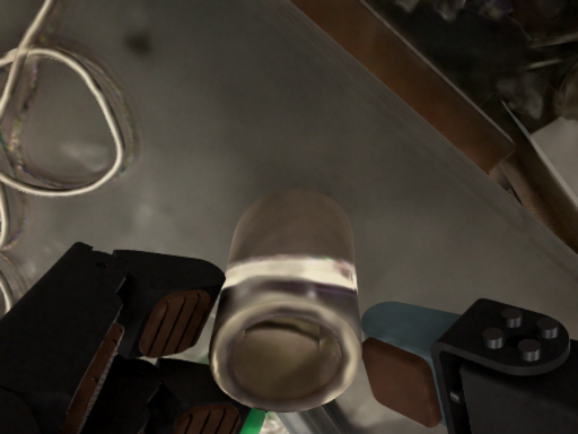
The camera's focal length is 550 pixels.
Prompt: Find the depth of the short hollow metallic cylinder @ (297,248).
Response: Close to 131 mm.

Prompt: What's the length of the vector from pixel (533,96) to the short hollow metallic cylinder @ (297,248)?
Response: About 905 mm, straight-line.

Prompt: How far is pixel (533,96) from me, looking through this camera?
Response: Estimated at 914 mm.

